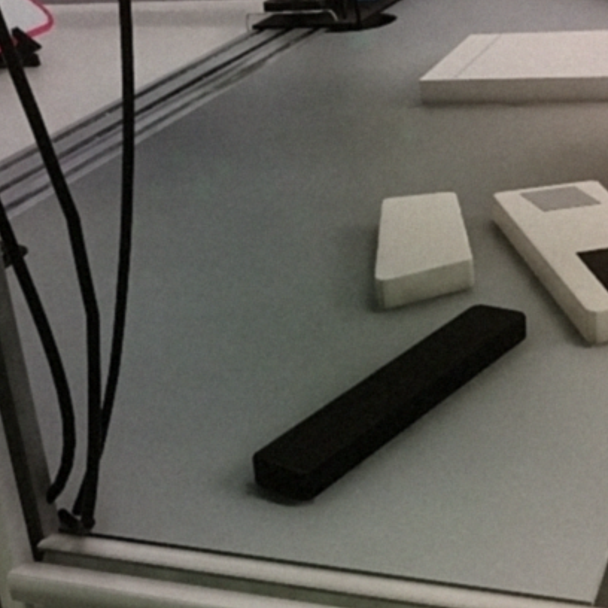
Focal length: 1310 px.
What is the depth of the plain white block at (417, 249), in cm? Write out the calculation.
Actual size ≈ 4.6 cm
Endpoints: (377, 254), (469, 244)
Apparent size = sqrt((469 - 377)^2 + (254 - 244)^2) = 93 px
Depth = focal length * actual size / apparent size = 1310 * 4.6 / 93 = 64.8 cm
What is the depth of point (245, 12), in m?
1.501
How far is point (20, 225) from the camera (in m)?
0.815
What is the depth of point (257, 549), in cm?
45.1
